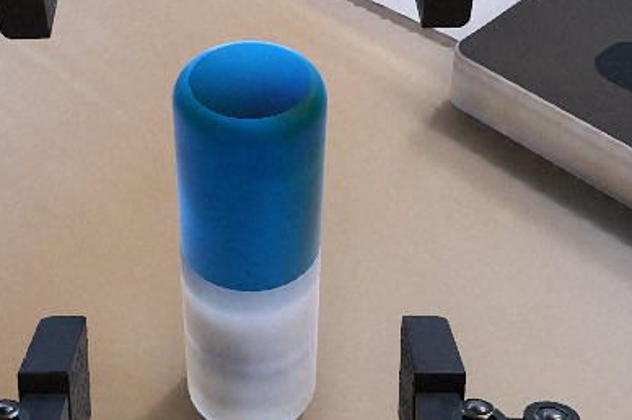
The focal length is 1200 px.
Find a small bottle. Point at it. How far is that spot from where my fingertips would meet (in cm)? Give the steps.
Where the fingertips would meet: pixel (244, 375), depth: about 19.0 cm
Small bottle: pixel (274, 375), depth: about 22.7 cm
Forward = object depth - fingertip depth = 22.7 - 19.0 = 3.7 cm
Right of the fingertips: about 0.5 cm
Down from the fingertips: about 0.9 cm
Total distance = sqrt(forward^2 + right^2 + down^2) = sqrt(3.7^2 + 0.5^2 + 0.9^2) = 3.8 cm
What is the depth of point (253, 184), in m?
0.195
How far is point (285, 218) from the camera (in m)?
0.202
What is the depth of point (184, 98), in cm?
19.5
